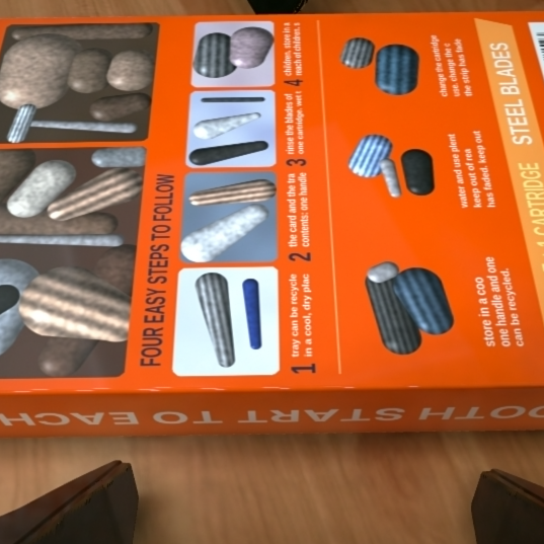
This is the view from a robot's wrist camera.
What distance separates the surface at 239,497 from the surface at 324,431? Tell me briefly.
Somewhere around 0.9 in.

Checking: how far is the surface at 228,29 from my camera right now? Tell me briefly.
7.2 in or so.

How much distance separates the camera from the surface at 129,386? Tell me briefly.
Its depth is about 5.2 in.

